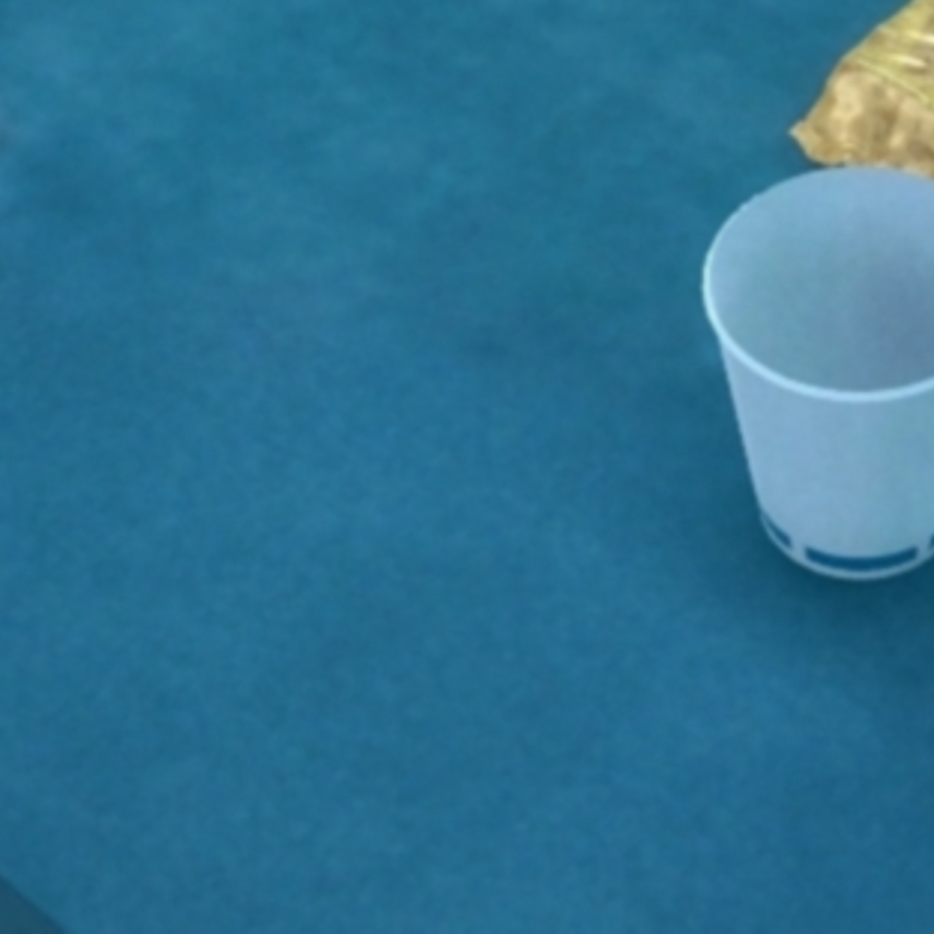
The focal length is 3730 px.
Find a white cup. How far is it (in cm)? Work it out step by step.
Position in the image: (863, 360)
Endpoints: (829, 167), (932, 556)
Apparent span = √((932 - 829)² + (556 - 167)²) = 402 px
Real span ≈ 11.1 cm
Distance = focal length × real span / apparent span = 3730 × 11.1 / 402 = 103.0 cm
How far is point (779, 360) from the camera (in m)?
1.027
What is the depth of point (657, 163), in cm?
112.4
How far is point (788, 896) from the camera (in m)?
0.954
